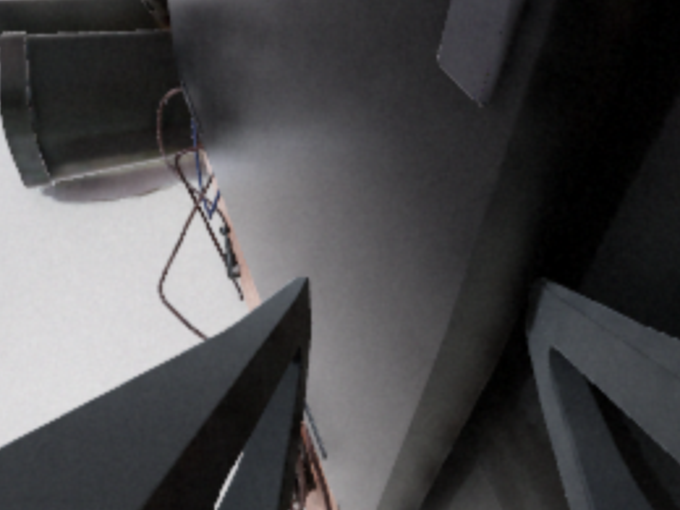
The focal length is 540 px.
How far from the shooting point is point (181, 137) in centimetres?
62.9

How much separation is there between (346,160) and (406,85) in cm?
4.2

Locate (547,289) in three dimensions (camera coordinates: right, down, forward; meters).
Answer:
(0.040, 0.004, 0.102)

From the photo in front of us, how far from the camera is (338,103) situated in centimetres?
13.5

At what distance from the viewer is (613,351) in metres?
0.078

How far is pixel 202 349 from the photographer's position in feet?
0.248

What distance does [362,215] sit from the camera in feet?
0.461

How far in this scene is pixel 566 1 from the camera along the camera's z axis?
0.062 meters

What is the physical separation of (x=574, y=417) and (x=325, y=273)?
0.099 meters

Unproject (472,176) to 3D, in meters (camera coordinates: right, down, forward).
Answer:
(0.023, -0.015, 0.091)

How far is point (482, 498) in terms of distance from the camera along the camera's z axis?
172mm

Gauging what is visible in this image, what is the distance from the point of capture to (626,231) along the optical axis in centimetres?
9.1

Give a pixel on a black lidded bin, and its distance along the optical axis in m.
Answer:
(85, 129), 0.569 m

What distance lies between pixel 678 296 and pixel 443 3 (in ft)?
0.201
